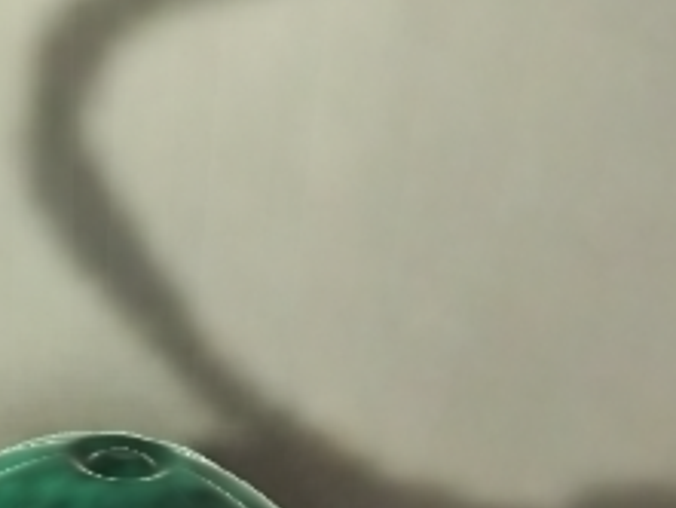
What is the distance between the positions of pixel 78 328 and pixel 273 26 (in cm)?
3.7

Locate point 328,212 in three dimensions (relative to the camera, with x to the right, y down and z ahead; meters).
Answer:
(-0.001, -0.004, 0.168)

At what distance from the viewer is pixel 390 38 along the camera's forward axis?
0.539ft

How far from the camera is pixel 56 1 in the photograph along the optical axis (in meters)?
0.16

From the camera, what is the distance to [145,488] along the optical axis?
0.14 m

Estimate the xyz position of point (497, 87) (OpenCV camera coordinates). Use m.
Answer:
(0.016, -0.017, 0.167)

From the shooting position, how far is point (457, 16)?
0.541ft

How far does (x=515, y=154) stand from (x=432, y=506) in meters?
0.04

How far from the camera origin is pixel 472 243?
171mm

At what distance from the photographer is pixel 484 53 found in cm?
16.6

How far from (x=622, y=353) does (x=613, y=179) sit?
0.02 metres

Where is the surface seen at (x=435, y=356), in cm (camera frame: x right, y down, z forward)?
(1.0, 1.1, 17.3)

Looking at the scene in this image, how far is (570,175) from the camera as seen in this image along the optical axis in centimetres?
17.1

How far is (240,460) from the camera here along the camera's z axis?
17.3cm

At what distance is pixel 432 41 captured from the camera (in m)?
0.17
